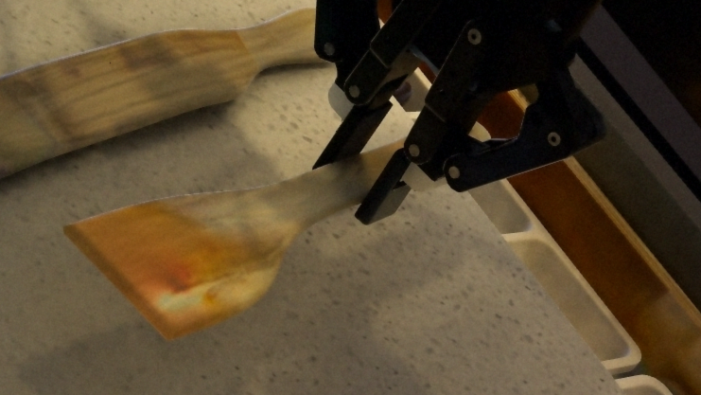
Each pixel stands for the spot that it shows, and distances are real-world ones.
d(pixel column 409, row 263, pixel column 254, row 344) = 118 millimetres
range pixel column 308, row 71 to pixel column 615, row 316 = 306 millimetres
distance between pixel column 187, row 157 and pixel column 557, row 71 = 164 millimetres
estimated depth of pixel column 254, row 344 = 866 millimetres
pixel column 187, row 157 depth from viewpoint = 929 millimetres
pixel column 622, row 216 z distance from camera = 1270 millimetres
pixel column 308, row 71 z distance from camera = 1030 millimetres
